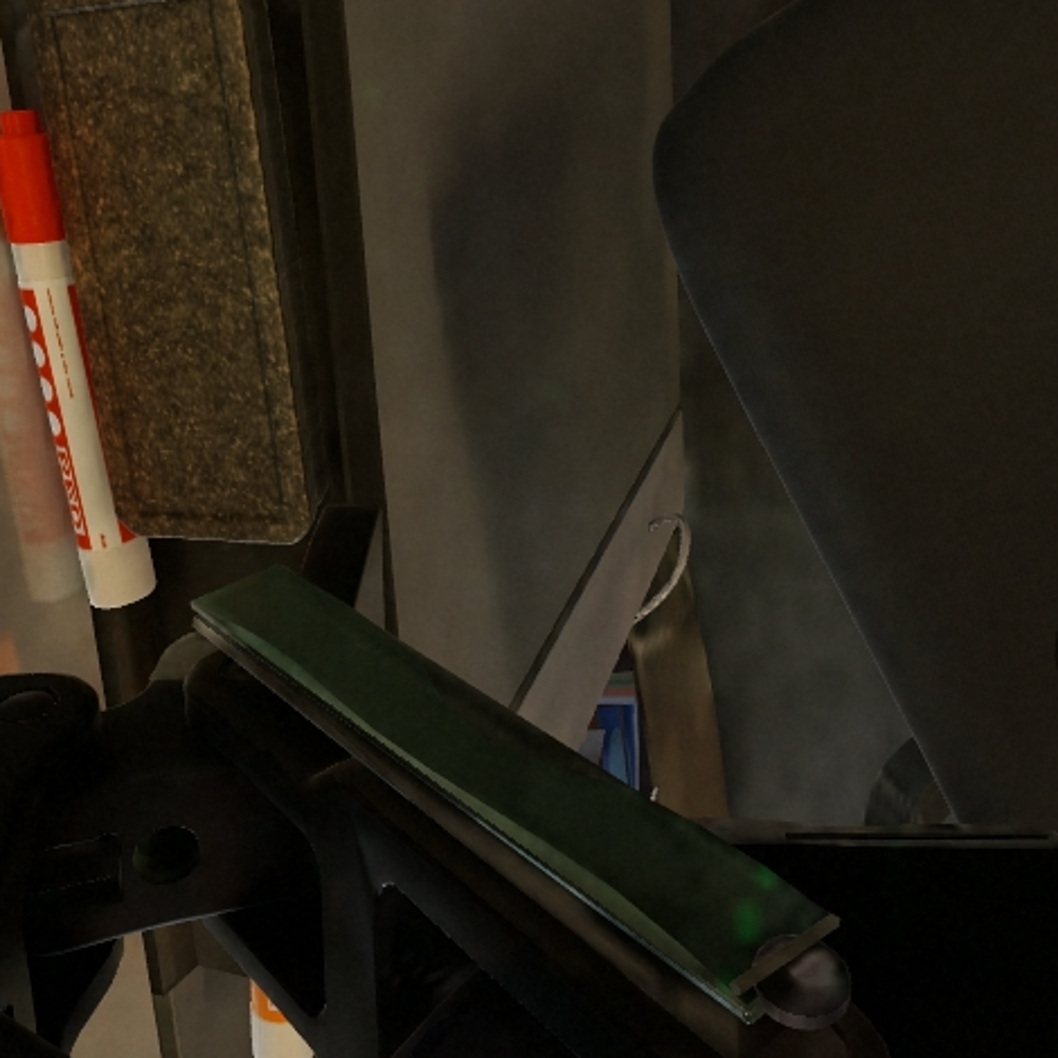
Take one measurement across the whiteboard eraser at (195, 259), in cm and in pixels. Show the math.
Physical size ≈ 5.1 cm
Endpoints: (72, 276), (299, 245)
Size in pixels = √((299 - 72)² + (276 - 245)²) = 229 px
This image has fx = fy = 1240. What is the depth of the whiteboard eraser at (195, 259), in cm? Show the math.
Distance = focal length · physical size / size in pixels = 1240 · 5.1 / 229 = 27.6 cm
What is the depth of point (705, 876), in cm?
7.2
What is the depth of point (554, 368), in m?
0.752
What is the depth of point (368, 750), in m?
0.089
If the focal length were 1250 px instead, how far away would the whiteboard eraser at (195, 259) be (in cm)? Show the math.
Distance = focal length · physical size / size in pixels = 1250 · 5.1 / 229 = 27.8 cm
